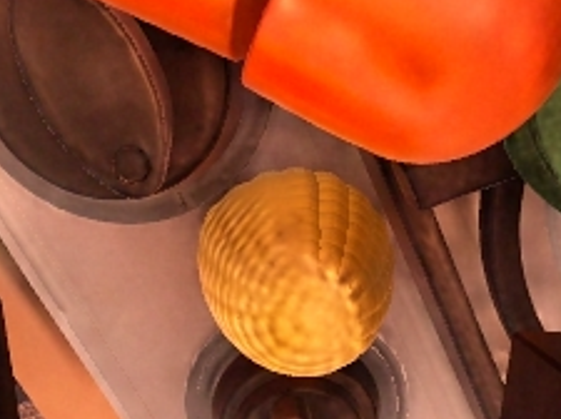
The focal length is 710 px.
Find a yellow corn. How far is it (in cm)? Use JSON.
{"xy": [302, 290], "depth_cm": 10.6}
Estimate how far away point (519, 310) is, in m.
0.131
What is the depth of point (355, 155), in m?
0.134
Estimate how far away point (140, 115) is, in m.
0.109
